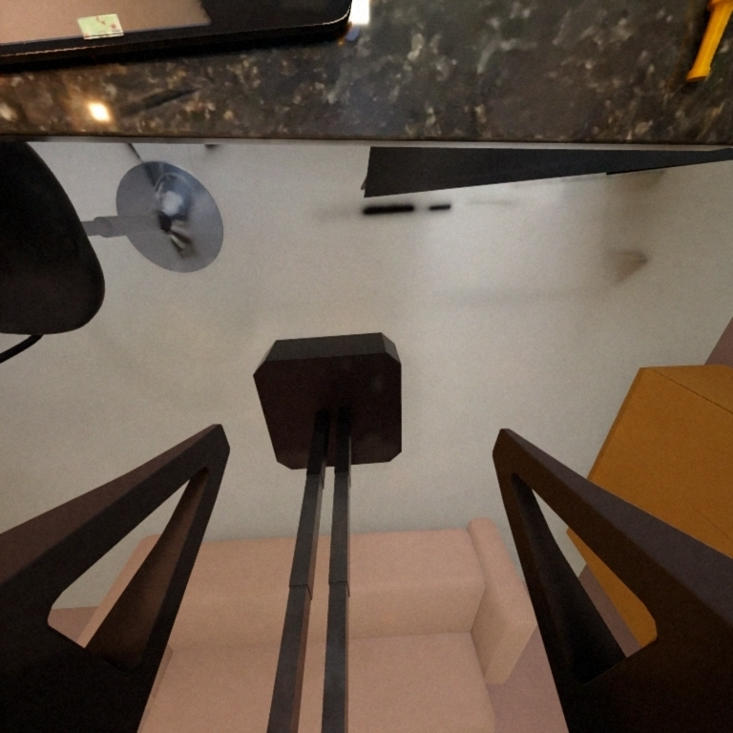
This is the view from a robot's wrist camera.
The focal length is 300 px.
Checking the yellow handled screwdriver at (724,11) against the black bar stool at (188,232), the one with less depth is the yellow handled screwdriver.
The spot at pixel (608,698) appears at a camera distance of 6 centimetres.
The distance from the camera to the spot at pixel (29,236) comes out to 55 centimetres.
The camera sees the spot at pixel (282,692) at a depth of 55 centimetres.
As far as I can tell, the spot at pixel (361,142) is 25 centimetres from the camera.
